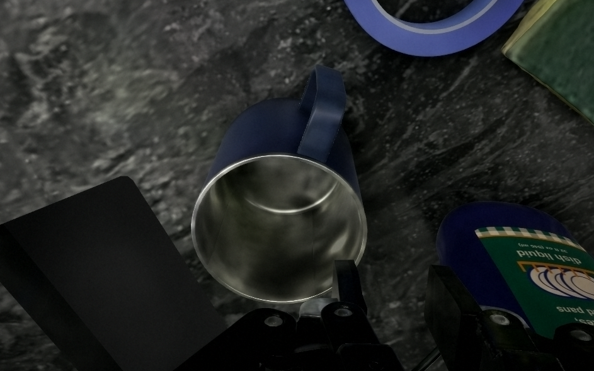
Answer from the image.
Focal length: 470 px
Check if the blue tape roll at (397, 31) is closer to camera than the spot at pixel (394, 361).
Nope.
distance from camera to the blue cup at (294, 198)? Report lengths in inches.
12.8 in.
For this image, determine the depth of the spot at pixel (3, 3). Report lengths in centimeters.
27.7 cm.
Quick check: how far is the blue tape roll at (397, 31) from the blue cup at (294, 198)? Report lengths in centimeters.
12.9 cm.
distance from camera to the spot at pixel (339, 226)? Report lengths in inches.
11.1 in.
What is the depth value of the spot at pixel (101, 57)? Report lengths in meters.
0.291 m.
